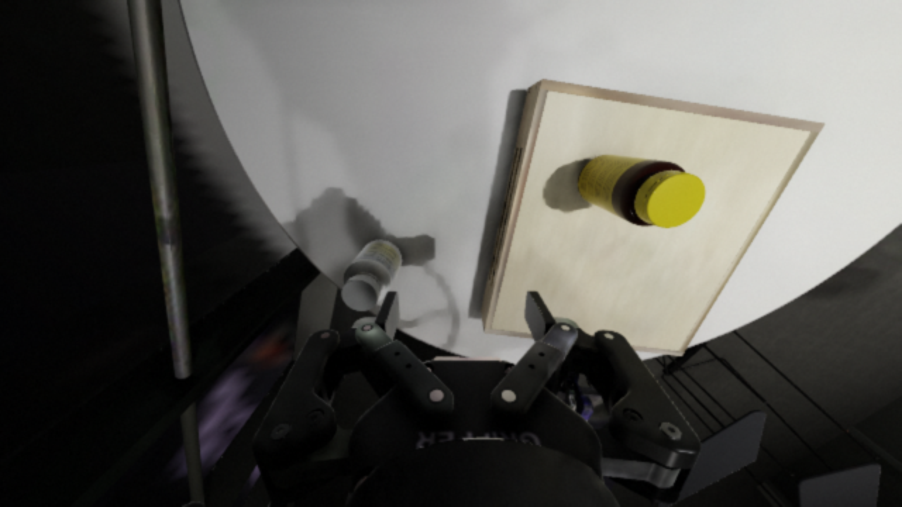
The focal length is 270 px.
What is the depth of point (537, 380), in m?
0.101
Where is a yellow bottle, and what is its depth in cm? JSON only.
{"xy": [616, 193], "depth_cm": 21.9}
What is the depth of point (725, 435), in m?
0.978
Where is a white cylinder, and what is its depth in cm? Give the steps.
Location: (362, 286)
Edges: (348, 280), (373, 305)
Size in pixels = √((373 - 348)² + (305 - 280)²) = 35 px
Real size ≈ 3.9 cm
Depth = focal length × real size / size in pixels = 270 × 3.9 / 35 = 30.1 cm
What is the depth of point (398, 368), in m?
0.107
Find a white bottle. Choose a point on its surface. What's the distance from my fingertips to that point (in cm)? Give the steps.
Where the fingertips would meet: at (461, 294), depth ≈ 19.6 cm
White bottle: at (386, 258), depth ≈ 33.9 cm
Ahead = object depth - fingertip depth = 33.9 - 19.6 = 14.3 cm
Right of the fingertips ≈ -8.8 cm
Down from the fingertips ≈ -2.3 cm
Straight-line distance = √(ahead² + right² + down²) = √(14.3² + (-8.8)² + (-2.3)²) = 16.9 cm
